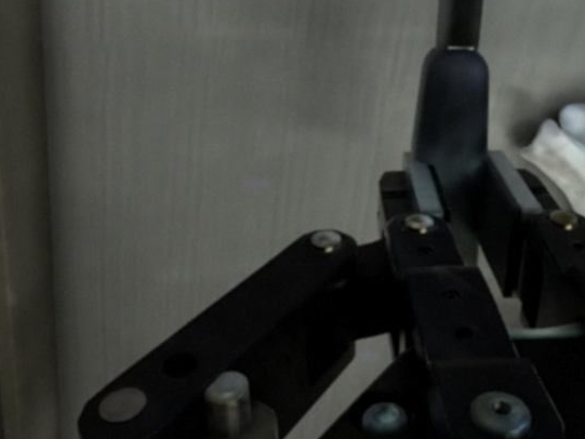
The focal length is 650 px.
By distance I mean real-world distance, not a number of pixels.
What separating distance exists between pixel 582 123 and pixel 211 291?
149 millimetres

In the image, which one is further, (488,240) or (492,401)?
(488,240)

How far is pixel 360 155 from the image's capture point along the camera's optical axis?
22.6 cm

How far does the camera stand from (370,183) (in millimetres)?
231

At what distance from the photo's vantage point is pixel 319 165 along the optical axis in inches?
9.02

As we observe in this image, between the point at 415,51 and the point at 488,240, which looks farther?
the point at 415,51

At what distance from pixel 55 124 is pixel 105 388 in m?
0.158

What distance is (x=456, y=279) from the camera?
99 mm

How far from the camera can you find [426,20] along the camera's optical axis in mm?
203

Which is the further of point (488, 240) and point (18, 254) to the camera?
point (18, 254)

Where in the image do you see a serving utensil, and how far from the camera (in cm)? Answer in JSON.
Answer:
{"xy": [449, 141], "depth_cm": 15.0}

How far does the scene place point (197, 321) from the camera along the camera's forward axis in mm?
101

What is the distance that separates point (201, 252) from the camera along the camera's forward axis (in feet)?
0.816

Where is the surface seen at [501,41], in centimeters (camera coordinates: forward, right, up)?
(20.4, 6.8, 5.8)

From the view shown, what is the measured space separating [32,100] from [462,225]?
140 millimetres

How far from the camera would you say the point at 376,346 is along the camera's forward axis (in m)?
0.266

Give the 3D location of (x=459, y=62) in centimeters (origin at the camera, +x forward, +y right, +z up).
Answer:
(14.1, 3.7, 3.5)

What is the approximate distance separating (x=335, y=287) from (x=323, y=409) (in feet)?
0.600
